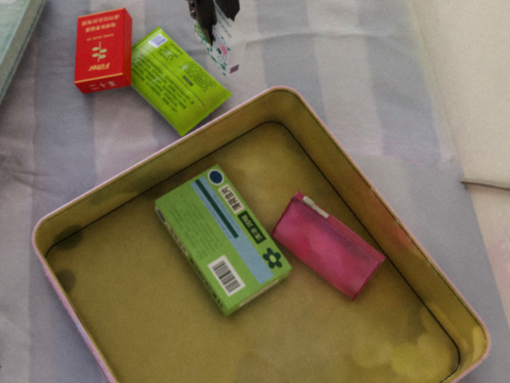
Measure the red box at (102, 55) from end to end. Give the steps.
Actual size ≈ 8.3 cm
Edge pixels: (102, 90), (103, 11)
Size in pixels = sqrt((103 - 102)^2 + (90 - 11)^2) = 79 px
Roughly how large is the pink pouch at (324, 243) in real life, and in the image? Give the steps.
Actual size ≈ 9.5 cm
Edge pixels: (283, 211), (369, 279)
Size in pixels = sqrt((369 - 283)^2 + (279 - 211)^2) = 110 px
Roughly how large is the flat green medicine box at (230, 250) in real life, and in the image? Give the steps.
Actual size ≈ 12.1 cm
Edge pixels: (185, 183), (260, 294)
Size in pixels = sqrt((260 - 185)^2 + (294 - 183)^2) = 134 px
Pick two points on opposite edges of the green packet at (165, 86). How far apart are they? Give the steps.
Actual size ≈ 6.3 cm
Edge pixels: (149, 103), (193, 60)
Size in pixels = sqrt((193 - 149)^2 + (103 - 60)^2) = 62 px
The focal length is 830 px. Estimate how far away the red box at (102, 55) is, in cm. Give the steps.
Distance = focal length * actual size / size in pixels = 830 * 8.3 / 79 = 87.2 cm
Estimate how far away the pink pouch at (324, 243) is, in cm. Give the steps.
Distance = focal length * actual size / size in pixels = 830 * 9.5 / 110 = 71.7 cm
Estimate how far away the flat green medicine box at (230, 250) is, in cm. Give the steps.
Distance = focal length * actual size / size in pixels = 830 * 12.1 / 134 = 74.9 cm
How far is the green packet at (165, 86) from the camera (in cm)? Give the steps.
Distance = focal length * actual size / size in pixels = 830 * 6.3 / 62 = 84.3 cm
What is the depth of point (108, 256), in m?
0.753
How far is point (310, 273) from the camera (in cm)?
75.6
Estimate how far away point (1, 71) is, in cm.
80.0
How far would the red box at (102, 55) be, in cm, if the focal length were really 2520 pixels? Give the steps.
Distance = focal length * actual size / size in pixels = 2520 * 8.3 / 79 = 264.8 cm
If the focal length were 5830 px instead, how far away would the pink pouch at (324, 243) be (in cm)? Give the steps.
Distance = focal length * actual size / size in pixels = 5830 * 9.5 / 110 = 503.5 cm
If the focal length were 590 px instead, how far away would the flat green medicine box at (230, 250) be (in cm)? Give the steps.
Distance = focal length * actual size / size in pixels = 590 * 12.1 / 134 = 53.3 cm
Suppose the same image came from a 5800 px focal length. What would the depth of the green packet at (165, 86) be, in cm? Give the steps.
Distance = focal length * actual size / size in pixels = 5800 * 6.3 / 62 = 589.4 cm
